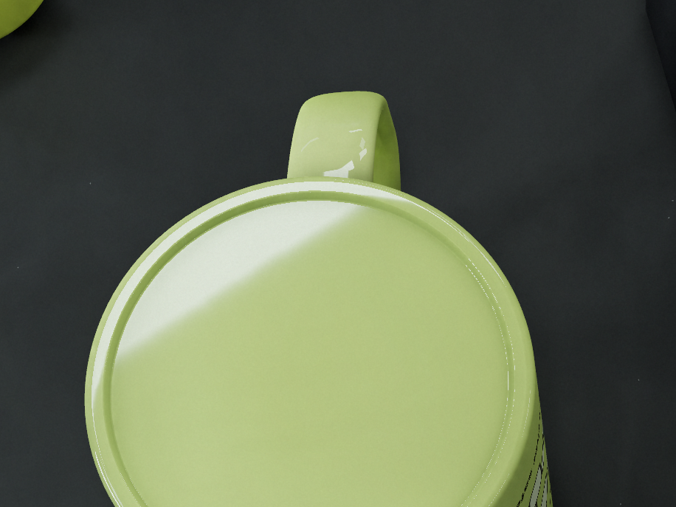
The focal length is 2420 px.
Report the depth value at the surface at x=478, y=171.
It's about 22.0 in away.
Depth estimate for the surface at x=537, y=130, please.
It's about 22.1 in away.
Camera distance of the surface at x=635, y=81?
Somewhere near 22.2 in.
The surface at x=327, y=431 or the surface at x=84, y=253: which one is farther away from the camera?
The surface at x=84, y=253 is more distant.
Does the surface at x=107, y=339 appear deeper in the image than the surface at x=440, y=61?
no
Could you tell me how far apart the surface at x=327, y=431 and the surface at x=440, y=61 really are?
Close to 6.1 in.
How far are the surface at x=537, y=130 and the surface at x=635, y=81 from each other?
Roughly 1.0 in.
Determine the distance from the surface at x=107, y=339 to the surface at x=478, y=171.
Roughly 5.4 in.
